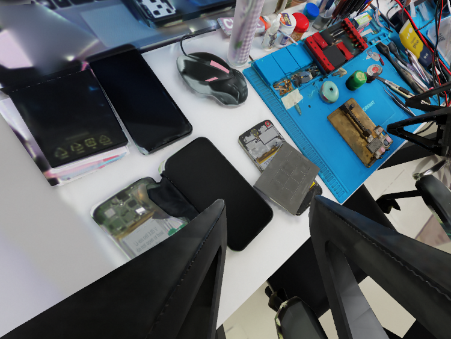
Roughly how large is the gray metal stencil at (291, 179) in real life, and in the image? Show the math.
True size ≈ 7.8 cm
Opposite edges: (268, 163), (308, 191)
Size in the image = sqrt((308 - 268)^2 + (191 - 163)^2) = 49 px
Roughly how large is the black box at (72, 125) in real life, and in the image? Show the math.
True size ≈ 11.0 cm
Opposite edges: (49, 80), (89, 157)
Size in the image = sqrt((89 - 49)^2 + (157 - 80)^2) = 87 px
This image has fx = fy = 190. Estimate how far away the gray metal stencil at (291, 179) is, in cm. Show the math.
Depth = focal length * true size / size in the image = 190 * 7.8 / 49 = 30.2 cm
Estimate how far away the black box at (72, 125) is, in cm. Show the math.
Depth = focal length * true size / size in the image = 190 * 11.0 / 87 = 24.0 cm
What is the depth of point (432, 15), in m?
0.50
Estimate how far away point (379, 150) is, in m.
0.35
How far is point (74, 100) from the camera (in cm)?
23.6
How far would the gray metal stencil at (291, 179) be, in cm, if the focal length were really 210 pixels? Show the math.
Depth = focal length * true size / size in the image = 210 * 7.8 / 49 = 33.4 cm
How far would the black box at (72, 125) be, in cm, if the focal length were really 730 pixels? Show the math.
Depth = focal length * true size / size in the image = 730 * 11.0 / 87 = 92.3 cm
